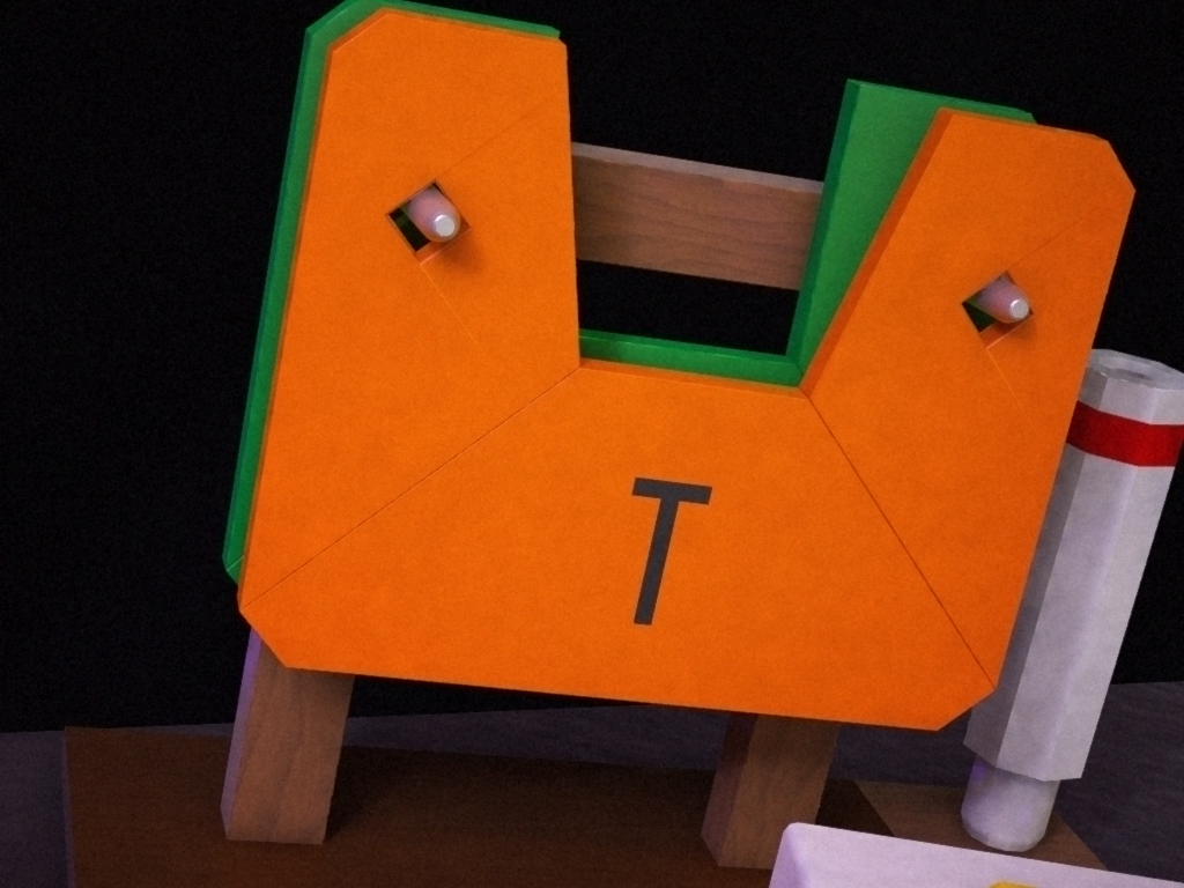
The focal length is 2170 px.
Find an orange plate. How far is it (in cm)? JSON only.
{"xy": [538, 527], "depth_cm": 39.8}
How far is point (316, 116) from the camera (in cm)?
38.9
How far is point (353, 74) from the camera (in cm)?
36.3
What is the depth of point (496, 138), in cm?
37.2
